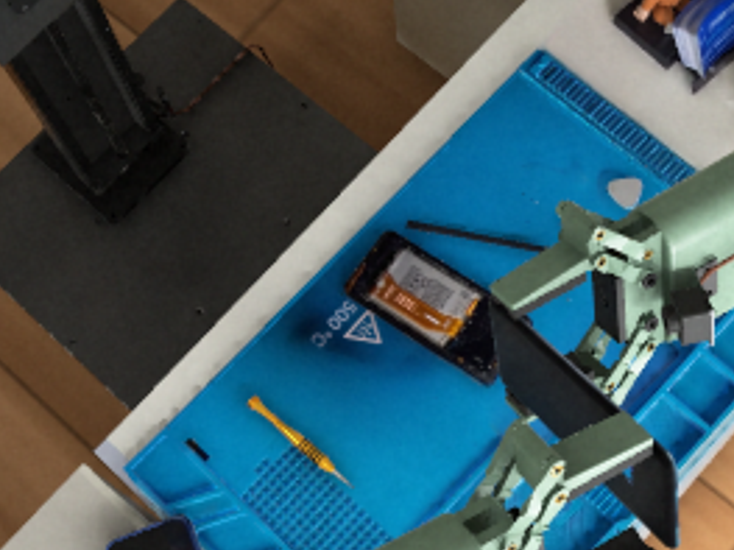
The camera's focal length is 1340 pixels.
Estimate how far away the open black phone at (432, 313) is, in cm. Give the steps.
True size ~ 7.7 cm
Edges: (415, 340), (460, 271)
Apparent size = sqrt((460 - 415)**2 + (340 - 271)**2) = 82 px
Depth = focal length * true size / apparent size = 1340 * 7.7 / 82 = 125.8 cm
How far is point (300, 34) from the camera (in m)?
2.523
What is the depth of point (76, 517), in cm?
118.9
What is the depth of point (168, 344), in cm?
194.9
